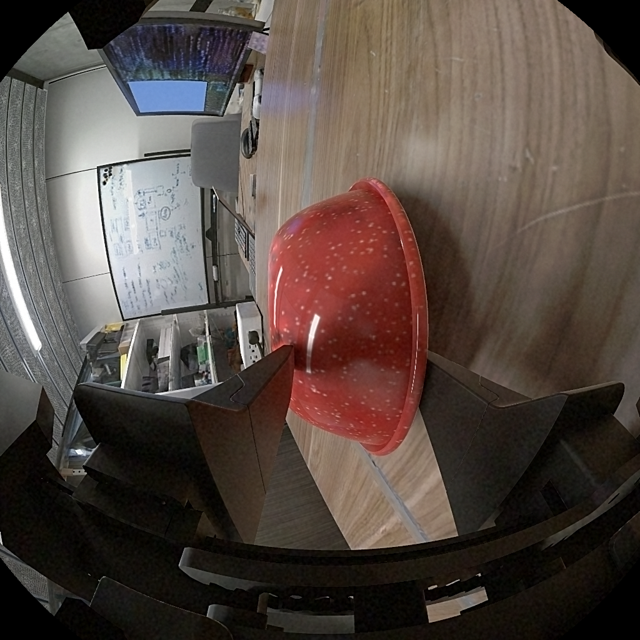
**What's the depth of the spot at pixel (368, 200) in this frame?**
11.2 centimetres.

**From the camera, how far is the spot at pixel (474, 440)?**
The spot at pixel (474, 440) sits about 6.0 centimetres away.

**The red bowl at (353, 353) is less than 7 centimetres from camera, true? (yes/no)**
No.

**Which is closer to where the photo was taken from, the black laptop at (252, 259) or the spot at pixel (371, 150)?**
The spot at pixel (371, 150), I think.

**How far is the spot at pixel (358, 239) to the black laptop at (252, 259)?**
The distance is about 81.6 centimetres.

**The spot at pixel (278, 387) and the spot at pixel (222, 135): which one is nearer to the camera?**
The spot at pixel (278, 387), I think.

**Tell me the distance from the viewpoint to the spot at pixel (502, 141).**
Looks like 8.0 centimetres.

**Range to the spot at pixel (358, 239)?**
It's 10.0 centimetres away.

